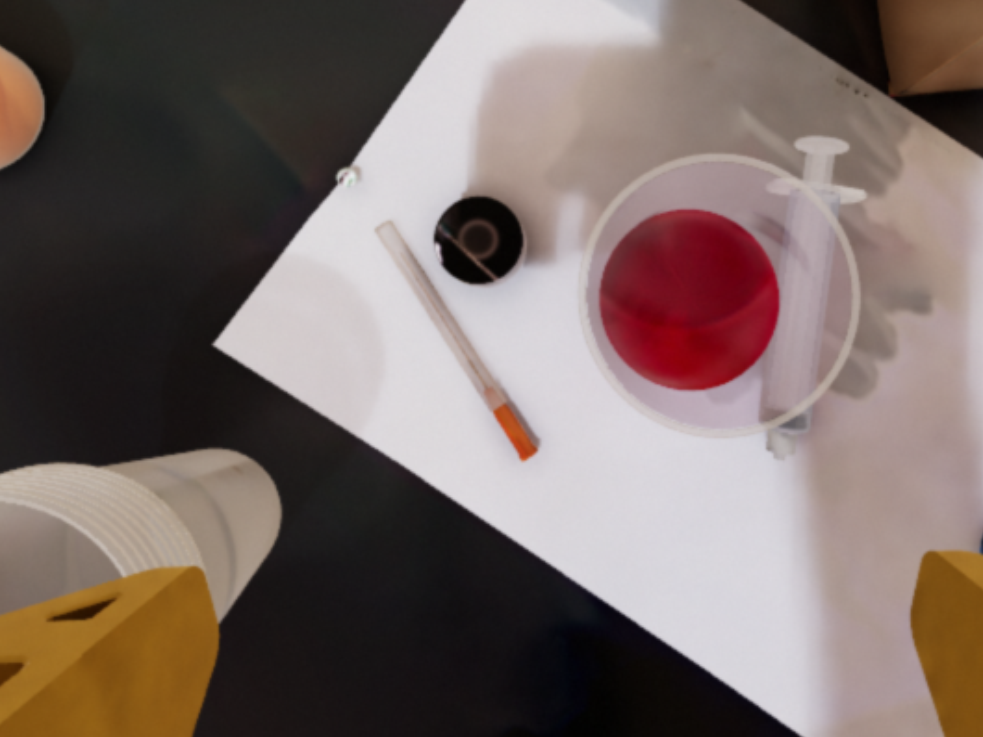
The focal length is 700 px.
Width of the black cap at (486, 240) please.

3.2 centimeters

